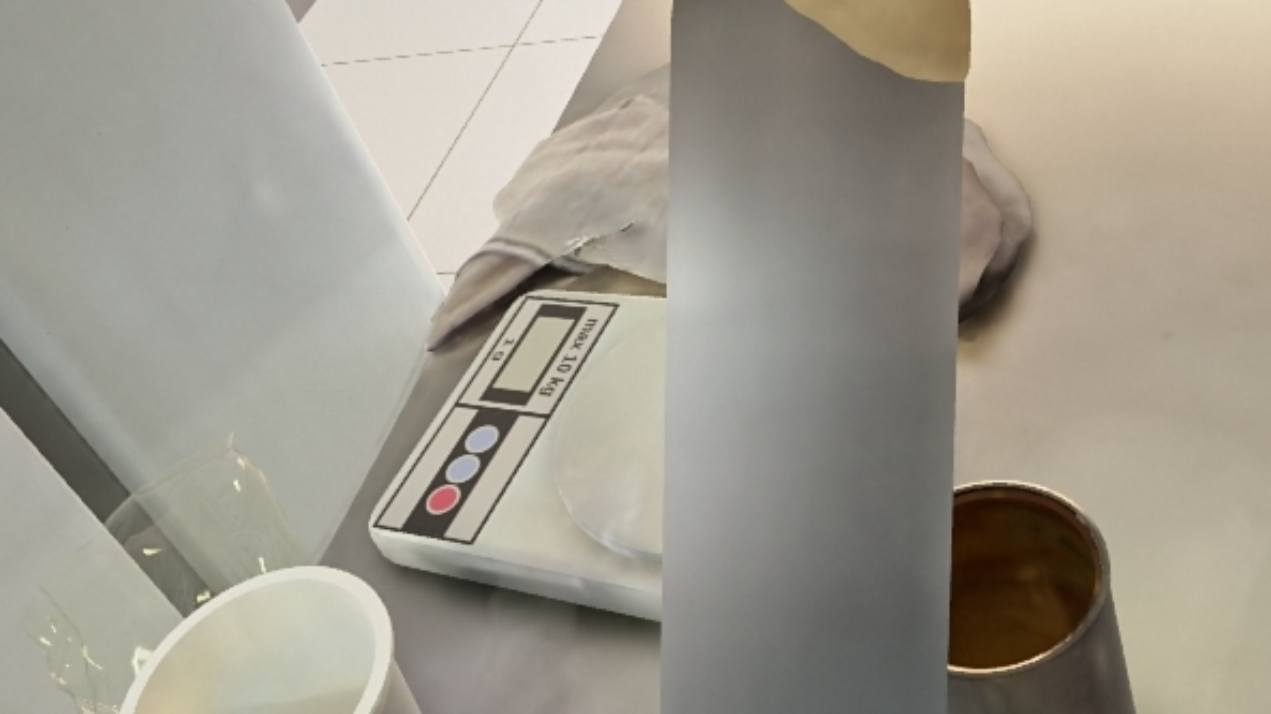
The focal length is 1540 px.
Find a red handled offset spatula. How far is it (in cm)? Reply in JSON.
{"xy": [841, 54], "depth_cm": 14.3}
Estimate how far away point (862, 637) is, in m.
0.15
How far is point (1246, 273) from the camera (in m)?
0.63
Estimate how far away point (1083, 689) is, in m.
0.42
